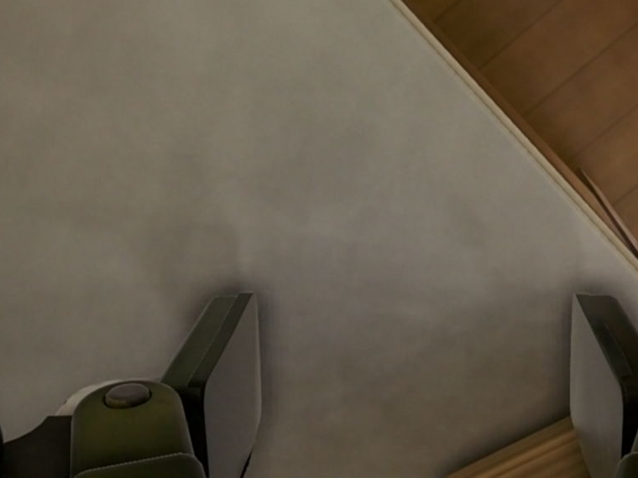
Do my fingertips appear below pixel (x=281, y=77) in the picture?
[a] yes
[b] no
[a]
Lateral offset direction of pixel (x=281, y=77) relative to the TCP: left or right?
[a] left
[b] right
[a]
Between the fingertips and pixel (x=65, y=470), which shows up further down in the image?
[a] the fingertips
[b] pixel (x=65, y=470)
[b]
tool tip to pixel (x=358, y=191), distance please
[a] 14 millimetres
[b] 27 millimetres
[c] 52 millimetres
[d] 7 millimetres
[b]
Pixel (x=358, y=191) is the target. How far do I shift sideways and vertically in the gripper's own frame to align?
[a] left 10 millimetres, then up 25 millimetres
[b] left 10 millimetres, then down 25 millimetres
[a]
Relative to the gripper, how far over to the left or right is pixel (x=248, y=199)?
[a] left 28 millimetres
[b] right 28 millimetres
[a]
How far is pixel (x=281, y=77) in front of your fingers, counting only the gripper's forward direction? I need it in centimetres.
0.5 centimetres
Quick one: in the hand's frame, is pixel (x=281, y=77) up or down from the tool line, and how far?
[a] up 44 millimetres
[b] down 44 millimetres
[a]
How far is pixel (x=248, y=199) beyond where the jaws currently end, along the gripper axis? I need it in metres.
0.006 metres
